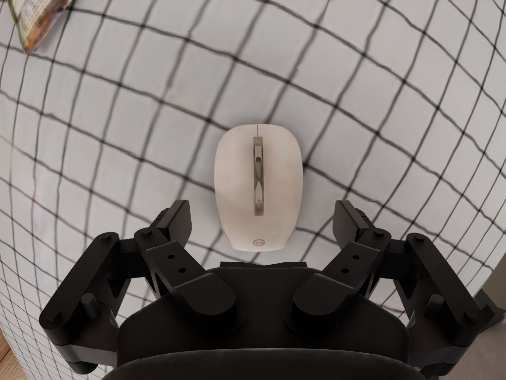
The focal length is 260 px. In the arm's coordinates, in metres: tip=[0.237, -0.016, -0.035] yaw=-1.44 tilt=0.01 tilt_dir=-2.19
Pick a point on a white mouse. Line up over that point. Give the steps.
White mouse: at (269, 168)
Where the gripper would land: (262, 205)
Offset right in the picture ≈ 0.005 m
Offset up in the picture ≈ 0.022 m
Picture right, in the arm's axes = (cos(yaw), sin(yaw)) = (cos(-1.44), sin(-1.44)) = (0.130, -0.991)
Picture up, in the arm's axes = (-sin(yaw), cos(yaw)) = (0.991, 0.130)
Move = offset right × picture right + offset up × picture up = 0.005 × (0.130, -0.991) + 0.022 × (0.991, 0.130) = (0.022, -0.002) m
New position = tip + move = (0.237, -0.016) + (0.022, -0.002) = (0.259, -0.018) m
Distance to move = √(0.022² + (-0.002)²) = 0.022 m
Lined up before moving (within 0.02 m)? 0.022 ≥ 0.02, so no
